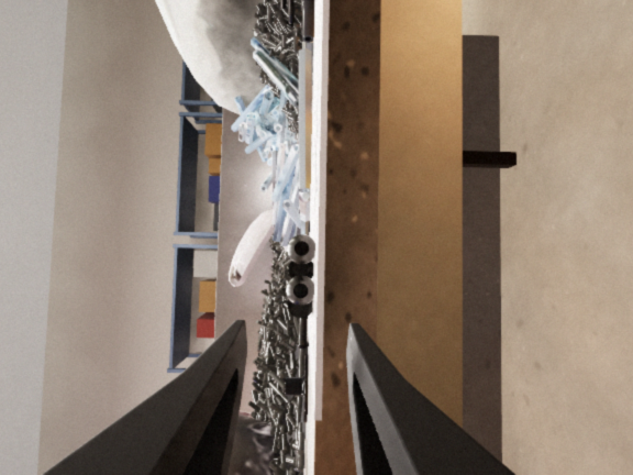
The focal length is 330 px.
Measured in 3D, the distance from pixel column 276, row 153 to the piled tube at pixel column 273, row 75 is 251 mm.
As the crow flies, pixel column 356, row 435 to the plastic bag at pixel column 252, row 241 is 830 mm.
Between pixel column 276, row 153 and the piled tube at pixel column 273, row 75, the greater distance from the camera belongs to pixel column 276, row 153.
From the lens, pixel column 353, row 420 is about 97 mm away.
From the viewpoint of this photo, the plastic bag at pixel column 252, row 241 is 901 mm away.
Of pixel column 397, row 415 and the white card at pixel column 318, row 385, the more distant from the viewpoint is the white card at pixel column 318, row 385.
